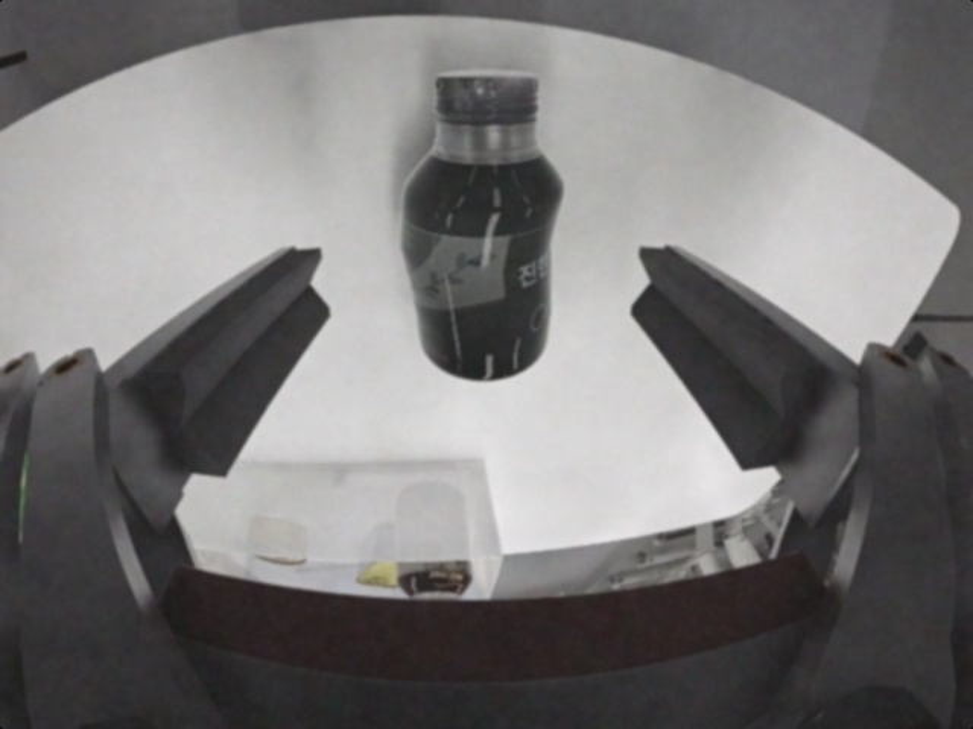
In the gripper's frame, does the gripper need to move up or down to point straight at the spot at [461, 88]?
Up
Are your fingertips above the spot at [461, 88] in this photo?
No
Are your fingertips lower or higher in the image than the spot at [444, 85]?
Lower
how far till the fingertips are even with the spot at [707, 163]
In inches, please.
3.8 in
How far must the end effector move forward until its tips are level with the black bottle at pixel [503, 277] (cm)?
3.2 cm
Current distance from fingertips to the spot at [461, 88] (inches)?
2.4 in
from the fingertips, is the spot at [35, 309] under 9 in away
No
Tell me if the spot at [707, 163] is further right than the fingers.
Yes
